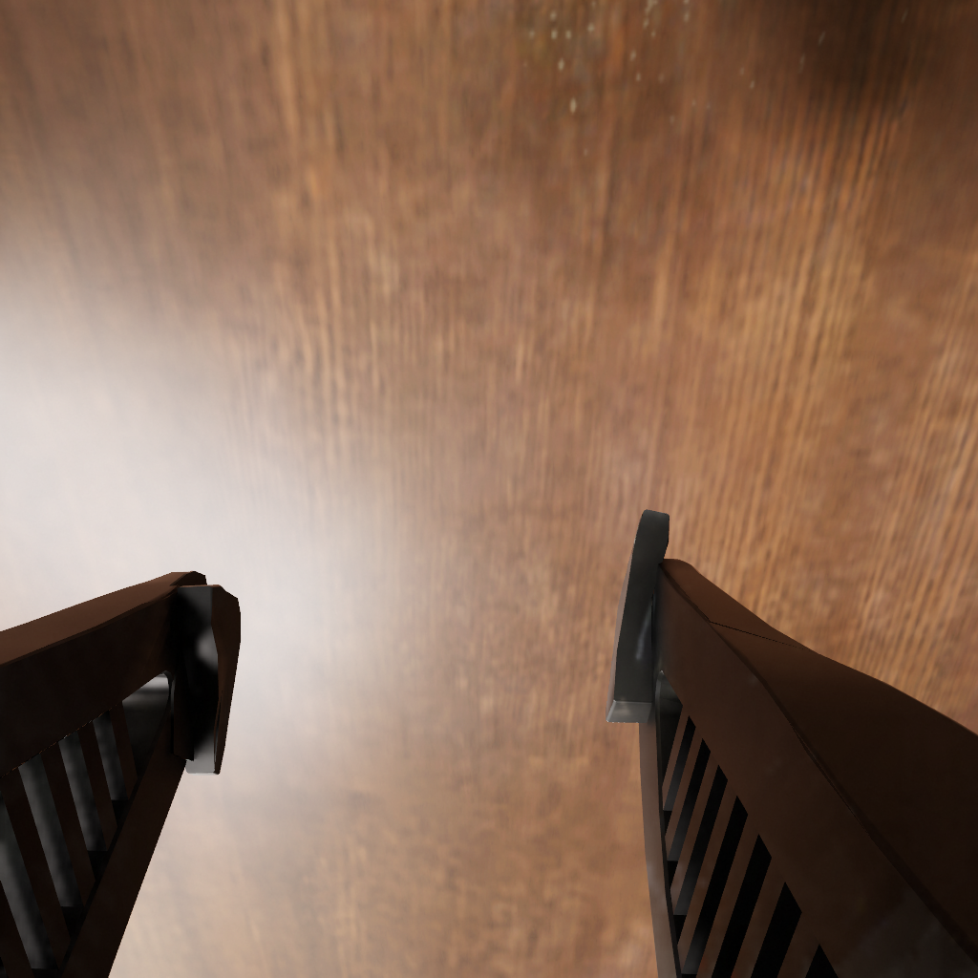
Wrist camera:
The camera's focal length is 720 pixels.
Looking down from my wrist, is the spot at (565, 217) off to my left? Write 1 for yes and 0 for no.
0

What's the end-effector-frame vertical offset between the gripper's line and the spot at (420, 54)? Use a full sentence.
Viewed through the wrist-mounted camera, the spot at (420, 54) is displaced vertically from the gripper's boresight by 7.1 cm up.

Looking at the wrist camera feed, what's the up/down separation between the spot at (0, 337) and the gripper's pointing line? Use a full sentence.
In the end effector frame, the vertical misalignment between the approach axis and the spot at (0, 337) is 1.7 cm up.

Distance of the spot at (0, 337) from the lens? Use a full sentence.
The distance between the lens and the spot at (0, 337) is 15.8 cm.

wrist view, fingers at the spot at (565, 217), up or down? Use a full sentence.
The gripper, to aim squarely at the spot at (565, 217), must move in the image up.

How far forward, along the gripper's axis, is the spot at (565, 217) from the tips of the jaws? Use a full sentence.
Only counting the approach direction, the spot at (565, 217) is forward of the fingertip plane by 7.7 cm.

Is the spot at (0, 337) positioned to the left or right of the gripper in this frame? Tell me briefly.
Measured against the claw, the spot at (0, 337) lies left.

